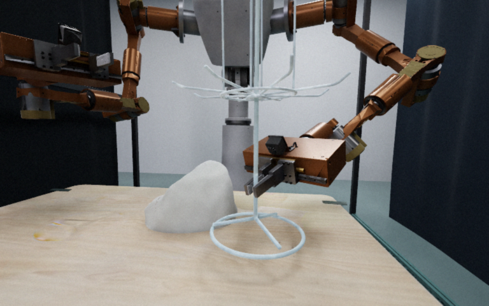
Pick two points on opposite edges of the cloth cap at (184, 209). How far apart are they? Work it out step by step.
Physical size ≈ 16.9 cm
Endpoints: (153, 230), (231, 180)
Apparent size = sqrt((231 - 153)^2 + (230 - 180)^2) = 93 px
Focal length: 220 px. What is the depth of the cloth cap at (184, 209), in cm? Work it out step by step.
Distance from the camera = focal length * physical size / apparent size = 220 * 16.9 / 93 = 40.0 cm
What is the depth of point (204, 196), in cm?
41.0
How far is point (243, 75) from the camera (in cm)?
104.6
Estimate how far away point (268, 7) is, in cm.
81.7
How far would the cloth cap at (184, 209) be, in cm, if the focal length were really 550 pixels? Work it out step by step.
Distance from the camera = focal length * physical size / apparent size = 550 * 16.9 / 93 = 99.9 cm
